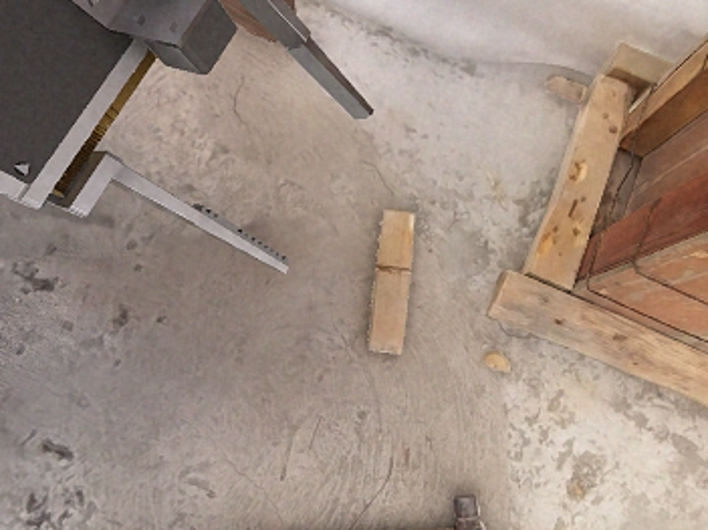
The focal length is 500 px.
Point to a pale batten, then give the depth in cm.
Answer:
(555, 240), 54.8 cm

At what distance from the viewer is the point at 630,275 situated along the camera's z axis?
44.3 cm

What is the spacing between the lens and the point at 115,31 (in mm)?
183

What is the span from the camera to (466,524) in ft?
1.633

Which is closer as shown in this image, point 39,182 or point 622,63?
point 39,182

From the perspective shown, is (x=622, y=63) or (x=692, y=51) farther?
(x=622, y=63)

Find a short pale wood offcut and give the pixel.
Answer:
(386, 311)

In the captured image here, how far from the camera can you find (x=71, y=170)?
20.2 cm

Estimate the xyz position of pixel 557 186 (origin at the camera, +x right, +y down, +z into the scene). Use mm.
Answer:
(250, -95, 586)

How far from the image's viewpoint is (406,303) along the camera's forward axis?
553 mm

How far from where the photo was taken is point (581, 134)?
57.8 centimetres

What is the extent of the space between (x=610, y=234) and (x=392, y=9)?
15.87 inches

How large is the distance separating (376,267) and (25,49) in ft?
1.392

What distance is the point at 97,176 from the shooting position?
0.195m

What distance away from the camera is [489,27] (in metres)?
0.642

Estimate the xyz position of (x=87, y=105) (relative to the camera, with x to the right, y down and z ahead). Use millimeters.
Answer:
(-93, -57, 187)

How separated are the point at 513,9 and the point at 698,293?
0.422 metres

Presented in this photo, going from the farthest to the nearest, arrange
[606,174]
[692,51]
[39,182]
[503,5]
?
1. [503,5]
2. [606,174]
3. [692,51]
4. [39,182]

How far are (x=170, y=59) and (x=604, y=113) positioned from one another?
554 millimetres
